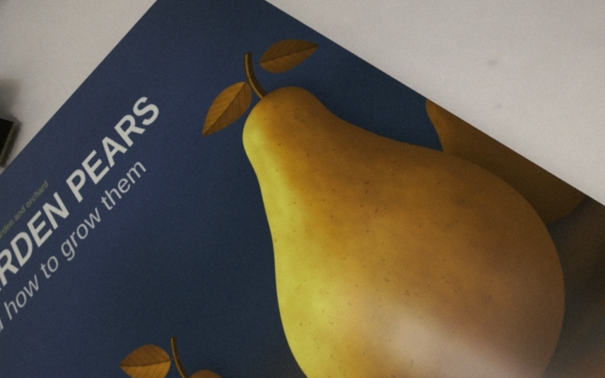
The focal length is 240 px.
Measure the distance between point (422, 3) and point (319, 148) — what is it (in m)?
0.116

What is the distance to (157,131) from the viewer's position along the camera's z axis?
10.2cm

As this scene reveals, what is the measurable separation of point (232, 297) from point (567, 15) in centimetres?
18.4

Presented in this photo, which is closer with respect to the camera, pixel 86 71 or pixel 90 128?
pixel 90 128

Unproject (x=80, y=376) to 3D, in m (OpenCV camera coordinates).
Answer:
(-0.075, 0.064, 0.087)

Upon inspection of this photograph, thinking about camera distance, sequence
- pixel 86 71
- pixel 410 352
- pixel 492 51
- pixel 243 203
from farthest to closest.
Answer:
pixel 86 71
pixel 492 51
pixel 243 203
pixel 410 352

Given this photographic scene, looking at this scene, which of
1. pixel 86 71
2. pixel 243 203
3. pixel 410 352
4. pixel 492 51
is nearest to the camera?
pixel 410 352

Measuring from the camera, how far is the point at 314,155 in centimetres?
7.8

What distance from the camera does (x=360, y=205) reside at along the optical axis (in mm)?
70

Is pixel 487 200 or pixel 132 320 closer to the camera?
pixel 487 200

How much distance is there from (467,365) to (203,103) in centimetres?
11.7

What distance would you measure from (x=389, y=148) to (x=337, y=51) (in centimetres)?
4.1

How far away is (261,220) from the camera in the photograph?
79 mm

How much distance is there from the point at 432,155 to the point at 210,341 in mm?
87

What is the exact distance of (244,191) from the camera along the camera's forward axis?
0.273 ft

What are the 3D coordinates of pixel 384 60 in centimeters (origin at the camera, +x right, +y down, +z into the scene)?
(4.5, -6.8, 12.6)

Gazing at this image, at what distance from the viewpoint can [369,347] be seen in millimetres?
61

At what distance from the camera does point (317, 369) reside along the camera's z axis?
2.50 inches

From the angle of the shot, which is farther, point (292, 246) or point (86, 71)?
point (86, 71)

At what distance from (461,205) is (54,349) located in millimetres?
146

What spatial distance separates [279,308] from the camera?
0.231 feet

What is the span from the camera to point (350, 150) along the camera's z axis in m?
0.074

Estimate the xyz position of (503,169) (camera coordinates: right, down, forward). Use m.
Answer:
(0.054, -0.005, 0.060)
